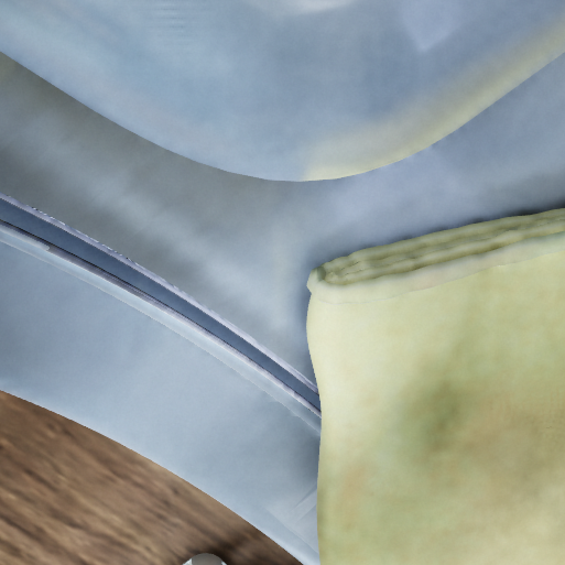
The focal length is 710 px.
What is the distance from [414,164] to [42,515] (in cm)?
18.8

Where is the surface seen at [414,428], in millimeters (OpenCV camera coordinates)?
(19, 21, 97)

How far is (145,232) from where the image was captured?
0.230ft

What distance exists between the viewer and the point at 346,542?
0.10 meters

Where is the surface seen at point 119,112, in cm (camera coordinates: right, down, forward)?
(-0.5, -0.5, 2.3)

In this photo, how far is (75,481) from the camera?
0.22 meters

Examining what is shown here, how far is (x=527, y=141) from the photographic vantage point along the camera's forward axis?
0.09 m

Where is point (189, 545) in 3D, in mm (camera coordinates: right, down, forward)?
(-30, 88, 235)

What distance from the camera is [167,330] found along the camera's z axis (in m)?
0.11

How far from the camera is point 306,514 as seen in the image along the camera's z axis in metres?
0.14

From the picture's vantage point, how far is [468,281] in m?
0.09

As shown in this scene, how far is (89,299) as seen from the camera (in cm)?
9.8

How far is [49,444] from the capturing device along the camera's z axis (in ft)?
0.71

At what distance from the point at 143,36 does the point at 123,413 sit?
10.3 cm

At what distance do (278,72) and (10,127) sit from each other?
0.127 feet
